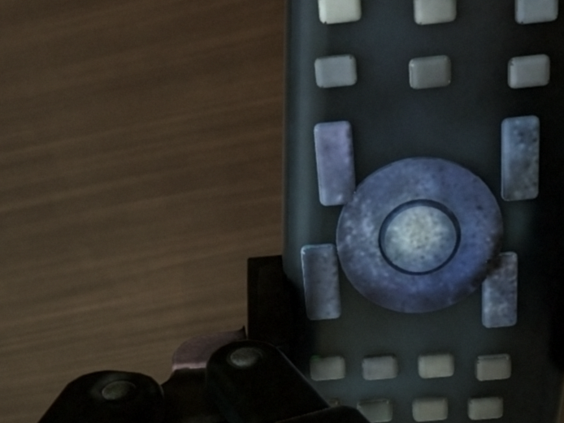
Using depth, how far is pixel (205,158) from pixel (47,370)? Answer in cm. about 11.4 cm
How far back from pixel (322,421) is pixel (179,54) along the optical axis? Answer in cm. about 20.3 cm
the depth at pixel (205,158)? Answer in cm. about 31.7 cm
